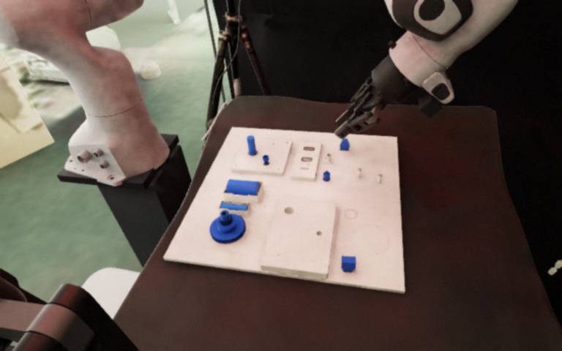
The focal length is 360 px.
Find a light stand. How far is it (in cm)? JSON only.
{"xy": [235, 31], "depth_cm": 94.7}
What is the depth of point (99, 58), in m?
0.613
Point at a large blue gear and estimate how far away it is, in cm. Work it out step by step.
Position in the image: (215, 228)
Edges: (210, 234), (245, 223)
Span in pixels = √((245 - 210)² + (234 - 223)²) = 37 px
True span ≈ 6.1 cm
Depth = focal length · true span / span in pixels = 360 · 6.1 / 37 = 59.4 cm
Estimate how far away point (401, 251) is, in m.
0.580
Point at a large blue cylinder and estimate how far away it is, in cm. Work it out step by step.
Position in the image: (245, 187)
Edges: (226, 186), (258, 189)
Span in pixels = √((258 - 226)² + (189 - 186)²) = 32 px
True span ≈ 6.0 cm
Depth = focal length · true span / span in pixels = 360 · 6.0 / 32 = 67.5 cm
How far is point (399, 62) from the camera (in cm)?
57.5
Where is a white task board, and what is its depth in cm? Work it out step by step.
Position in the image: (293, 211)
Edges: (199, 187), (400, 215)
Span in pixels = √((400 - 199)² + (215 - 187)²) = 203 px
True span ≈ 38.4 cm
Depth = focal length · true span / span in pixels = 360 · 38.4 / 203 = 68.1 cm
